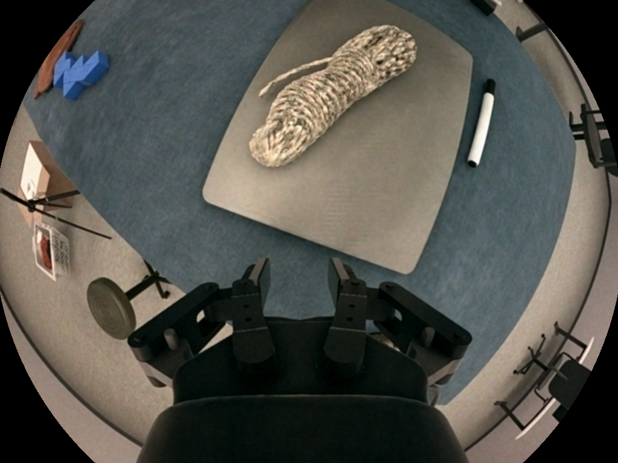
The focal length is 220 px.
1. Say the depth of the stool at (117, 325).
0.494 m
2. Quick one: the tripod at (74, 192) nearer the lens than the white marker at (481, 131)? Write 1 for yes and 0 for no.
0
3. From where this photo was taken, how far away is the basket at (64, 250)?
0.770 m
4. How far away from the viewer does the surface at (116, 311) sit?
0.483 m
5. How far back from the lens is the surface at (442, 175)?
0.184 m
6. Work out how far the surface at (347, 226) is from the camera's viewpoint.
0.186 m
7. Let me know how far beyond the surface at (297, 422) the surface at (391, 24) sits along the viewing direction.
0.129 m
